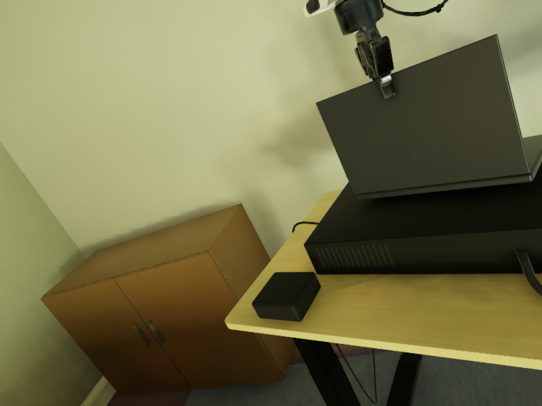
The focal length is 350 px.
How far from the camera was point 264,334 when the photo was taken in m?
1.66

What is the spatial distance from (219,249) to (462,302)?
42.70 inches

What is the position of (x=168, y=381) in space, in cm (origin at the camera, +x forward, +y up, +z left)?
(192.9, -97.8, 56.1)

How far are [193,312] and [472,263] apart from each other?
4.253ft

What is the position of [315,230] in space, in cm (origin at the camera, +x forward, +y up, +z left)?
(83.4, -6.6, -10.4)

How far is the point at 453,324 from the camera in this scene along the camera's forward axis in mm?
554

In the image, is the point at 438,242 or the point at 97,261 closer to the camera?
the point at 438,242

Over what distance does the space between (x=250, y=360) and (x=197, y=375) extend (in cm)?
35.6

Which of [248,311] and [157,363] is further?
[157,363]

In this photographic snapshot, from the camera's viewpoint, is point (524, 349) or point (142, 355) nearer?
point (524, 349)

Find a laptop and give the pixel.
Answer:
(462,143)

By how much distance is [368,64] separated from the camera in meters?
0.62

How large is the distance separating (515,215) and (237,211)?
131.4cm

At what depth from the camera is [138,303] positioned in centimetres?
169.1

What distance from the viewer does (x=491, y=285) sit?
0.59 metres

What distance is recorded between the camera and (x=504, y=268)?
0.59 metres

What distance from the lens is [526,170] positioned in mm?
574

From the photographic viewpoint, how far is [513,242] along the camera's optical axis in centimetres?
56.4
